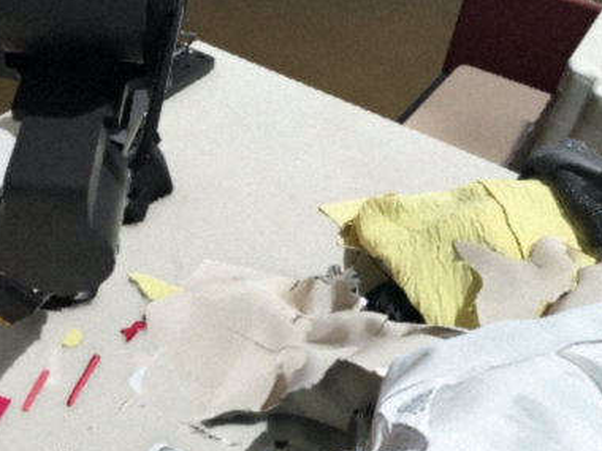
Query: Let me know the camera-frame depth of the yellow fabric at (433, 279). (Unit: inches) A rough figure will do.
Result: 20 inches
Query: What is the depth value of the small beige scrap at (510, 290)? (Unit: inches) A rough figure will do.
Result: 19 inches
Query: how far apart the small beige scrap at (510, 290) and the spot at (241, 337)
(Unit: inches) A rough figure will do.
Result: 7 inches
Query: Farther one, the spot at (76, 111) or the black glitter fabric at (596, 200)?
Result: the black glitter fabric at (596, 200)
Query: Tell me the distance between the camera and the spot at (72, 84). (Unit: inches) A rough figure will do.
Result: 13 inches
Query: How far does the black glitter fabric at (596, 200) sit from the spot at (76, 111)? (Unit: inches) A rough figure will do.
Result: 14 inches
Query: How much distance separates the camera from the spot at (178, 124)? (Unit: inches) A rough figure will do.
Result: 28 inches
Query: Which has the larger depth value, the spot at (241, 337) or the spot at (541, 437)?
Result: the spot at (241, 337)
